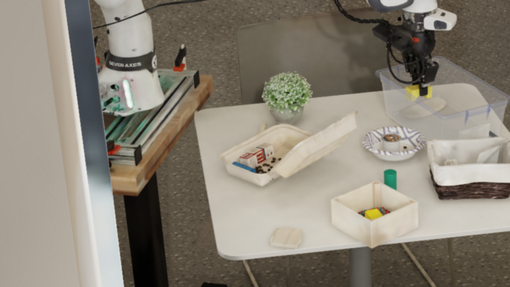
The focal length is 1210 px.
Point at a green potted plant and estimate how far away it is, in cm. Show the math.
Location: (290, 111)
Edges: (276, 74), (300, 117)
Size in pixels = √((300 - 276)² + (117 - 74)²) = 49 px
Real size ≈ 12.5 cm
Distance = focal length · real size / size in pixels = 1210 · 12.5 / 49 = 308.7 cm
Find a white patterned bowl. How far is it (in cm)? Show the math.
Location: (414, 146)
Edges: (362, 143), (425, 143)
Size in pixels = 425 - 362 = 63 px
Real size ≈ 15.0 cm
Distance = focal length · real size / size in pixels = 1210 · 15.0 / 63 = 288.1 cm
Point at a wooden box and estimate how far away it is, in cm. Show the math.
Location: (368, 198)
Edges: (339, 228), (412, 198)
Size in pixels = √((412 - 339)² + (228 - 198)²) = 79 px
Real size ≈ 16.9 cm
Distance = focal length · real size / size in pixels = 1210 · 16.9 / 79 = 258.8 cm
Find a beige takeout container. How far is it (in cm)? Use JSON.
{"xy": [286, 136], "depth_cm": 300.0}
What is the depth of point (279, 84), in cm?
307.1
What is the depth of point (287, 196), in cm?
276.3
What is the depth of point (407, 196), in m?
2.597
